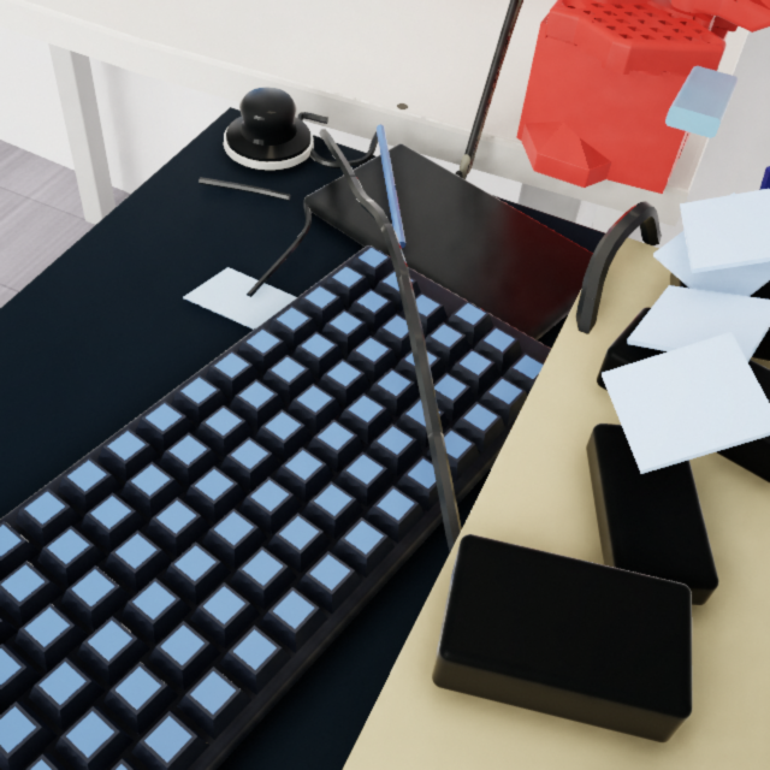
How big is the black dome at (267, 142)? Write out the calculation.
True size ≈ 4.5 cm
Edges: (254, 169), (291, 96)
Size in the image = sqrt((291 - 254)^2 + (169 - 96)^2) = 82 px
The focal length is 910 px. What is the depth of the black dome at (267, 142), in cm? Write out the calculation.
Depth = focal length * true size / size in the image = 910 * 4.5 / 82 = 49.9 cm
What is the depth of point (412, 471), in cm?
35.3
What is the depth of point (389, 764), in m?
0.23
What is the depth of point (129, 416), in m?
0.39
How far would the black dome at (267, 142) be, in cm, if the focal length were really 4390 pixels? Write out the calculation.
Depth = focal length * true size / size in the image = 4390 * 4.5 / 82 = 240.9 cm
